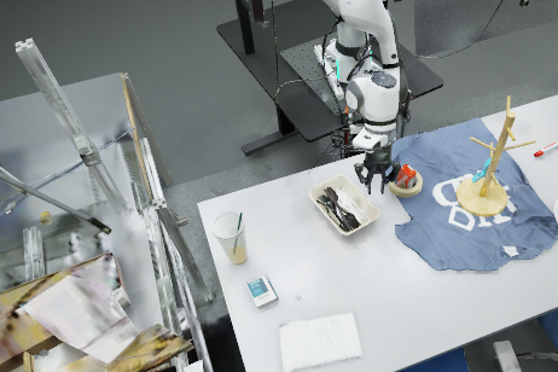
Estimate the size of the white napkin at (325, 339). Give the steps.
Physical size ≈ 21.8 cm
Edges: (280, 350), (358, 333)
Apparent size = √((358 − 280)² + (350 − 333)²) = 80 px
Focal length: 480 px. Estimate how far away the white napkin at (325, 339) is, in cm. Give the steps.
Depth = focal length × physical size / apparent size = 480 × 21.8 / 80 = 130.8 cm
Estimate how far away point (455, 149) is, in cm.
171.9
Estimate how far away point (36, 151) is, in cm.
180.9
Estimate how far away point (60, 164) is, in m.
1.760
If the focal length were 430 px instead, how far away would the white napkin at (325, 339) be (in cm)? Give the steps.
Depth = focal length × physical size / apparent size = 430 × 21.8 / 80 = 117.2 cm
